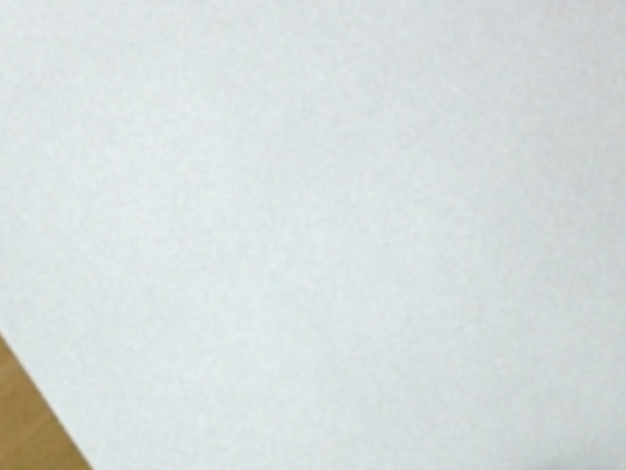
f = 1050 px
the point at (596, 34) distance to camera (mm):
324
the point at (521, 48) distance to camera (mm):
332
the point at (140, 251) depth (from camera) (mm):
358
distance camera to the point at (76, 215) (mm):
373
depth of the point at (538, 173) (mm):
315
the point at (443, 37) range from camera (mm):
344
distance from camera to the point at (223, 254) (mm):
346
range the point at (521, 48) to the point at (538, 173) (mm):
45
